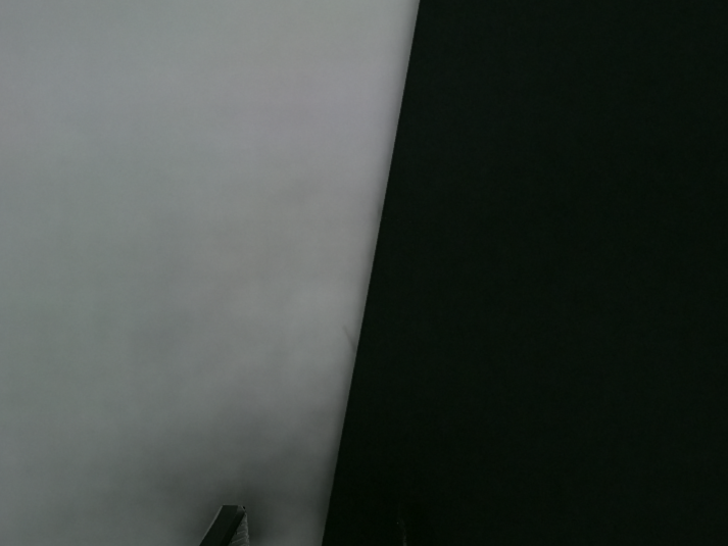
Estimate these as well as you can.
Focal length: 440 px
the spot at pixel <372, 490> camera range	0.127 metres.
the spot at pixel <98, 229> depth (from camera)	0.115 metres.
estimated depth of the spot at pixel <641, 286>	0.135 metres.
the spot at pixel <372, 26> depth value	0.121 metres.
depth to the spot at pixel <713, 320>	0.139 metres.
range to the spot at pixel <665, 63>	0.131 metres.
